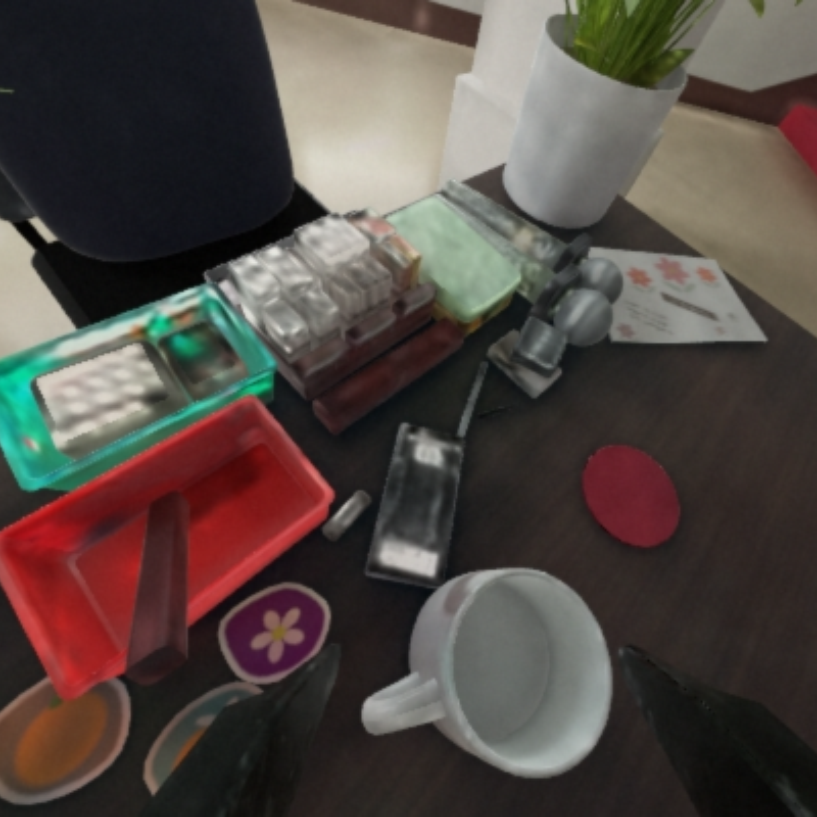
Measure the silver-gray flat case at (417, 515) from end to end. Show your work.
Real size ~ 11.2 cm
Edge pixels: (402, 582), (438, 431)
Size in the image = sqrt((438 - 402)**2 + (582 - 431)**2) = 155 px
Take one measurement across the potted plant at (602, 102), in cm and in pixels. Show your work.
Real size ~ 14.5 cm
Edge pixels: (529, 78), (661, 122)
Size in the image = sqrt((661 - 529)**2 + (122 - 78)**2) = 139 px
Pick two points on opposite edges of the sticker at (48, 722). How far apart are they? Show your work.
Real size ~ 5.8 cm
Edge pixels: (27, 690), (88, 781)
Size in the image = sqrt((88 - 27)**2 + (781 - 690)**2) = 110 px
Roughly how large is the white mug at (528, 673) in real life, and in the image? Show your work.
Real size ~ 11.3 cm
Edge pixels: (410, 639), (610, 697)
Size in the image = sqrt((610 - 410)**2 + (697 - 639)**2) = 208 px
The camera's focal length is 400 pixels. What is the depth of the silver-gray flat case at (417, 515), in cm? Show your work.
Depth = focal length * real size / size in the image = 400 * 11.2 / 155 = 28.9 cm
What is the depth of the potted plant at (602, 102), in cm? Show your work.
Depth = focal length * real size / size in the image = 400 * 14.5 / 139 = 41.7 cm
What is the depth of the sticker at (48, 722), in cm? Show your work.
Depth = focal length * real size / size in the image = 400 * 5.8 / 110 = 21.1 cm
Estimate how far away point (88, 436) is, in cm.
23.8
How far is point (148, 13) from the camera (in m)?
0.454
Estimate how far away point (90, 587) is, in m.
0.238
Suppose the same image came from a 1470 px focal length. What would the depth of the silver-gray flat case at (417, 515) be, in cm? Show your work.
Depth = focal length * real size / size in the image = 1470 * 11.2 / 155 = 106.2 cm
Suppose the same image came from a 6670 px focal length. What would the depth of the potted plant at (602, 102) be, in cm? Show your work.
Depth = focal length * real size / size in the image = 6670 * 14.5 / 139 = 695.8 cm
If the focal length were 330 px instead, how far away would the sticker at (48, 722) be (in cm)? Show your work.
Depth = focal length * real size / size in the image = 330 * 5.8 / 110 = 17.4 cm
